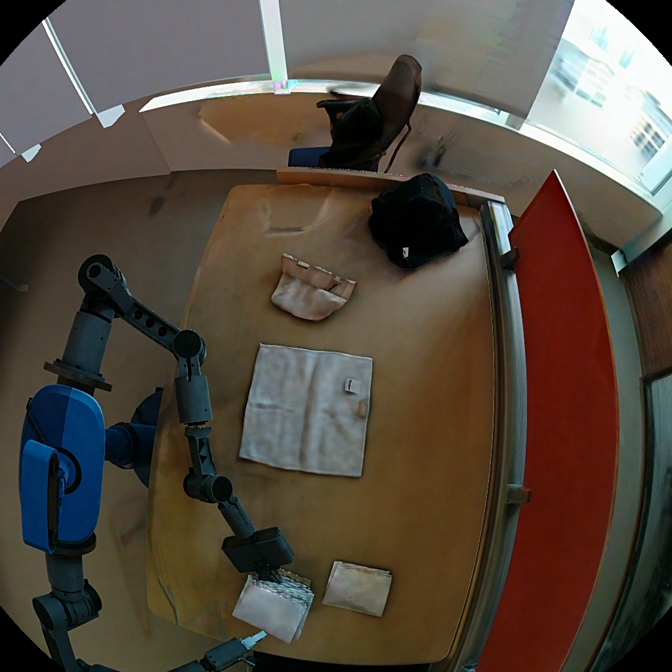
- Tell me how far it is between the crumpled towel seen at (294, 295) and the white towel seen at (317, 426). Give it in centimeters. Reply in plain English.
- The real-world distance between the crumpled towel seen at (294, 295) and the white towel seen at (317, 426) is approximately 35.4 cm.
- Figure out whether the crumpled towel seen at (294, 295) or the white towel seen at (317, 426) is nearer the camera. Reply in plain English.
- Of the two, the white towel seen at (317, 426) and the crumpled towel seen at (294, 295), the one nearest the camera is the white towel.
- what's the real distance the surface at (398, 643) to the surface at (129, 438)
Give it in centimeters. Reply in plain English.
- The direct distance between the surface at (398, 643) and the surface at (129, 438) works out to 101.1 cm.
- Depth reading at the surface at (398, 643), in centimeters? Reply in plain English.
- The depth of the surface at (398, 643) is 48.8 cm.
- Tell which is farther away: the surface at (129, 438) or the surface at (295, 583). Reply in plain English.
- Given the surface at (129, 438) and the surface at (295, 583), the farther one from the lens is the surface at (129, 438).
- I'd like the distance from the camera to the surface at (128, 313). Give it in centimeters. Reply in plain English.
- The z-distance from the camera to the surface at (128, 313) is 57.4 cm.
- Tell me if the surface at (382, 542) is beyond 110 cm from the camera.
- No.
